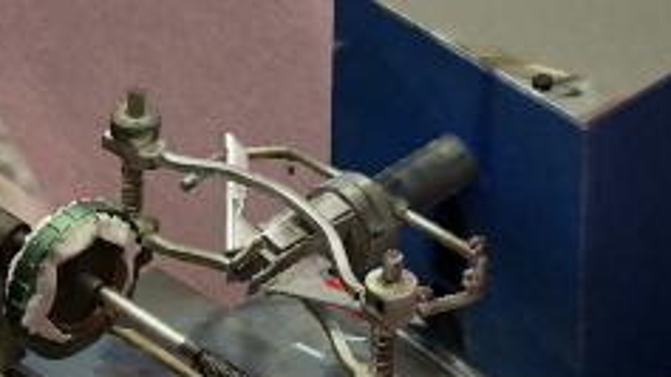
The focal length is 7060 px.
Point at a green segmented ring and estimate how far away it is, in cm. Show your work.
Position in the image: (72, 250)
Opposite edges: (28, 349), (114, 207)
Apparent span = sqrt((114 - 28)**2 + (349 - 207)**2) = 166 px
Real span ~ 9.8 cm
Distance from the camera = focal length * real span / apparent span = 7060 * 9.8 / 166 = 416.8 cm
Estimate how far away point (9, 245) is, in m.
4.196
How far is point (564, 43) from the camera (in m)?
4.245
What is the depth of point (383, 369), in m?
4.132
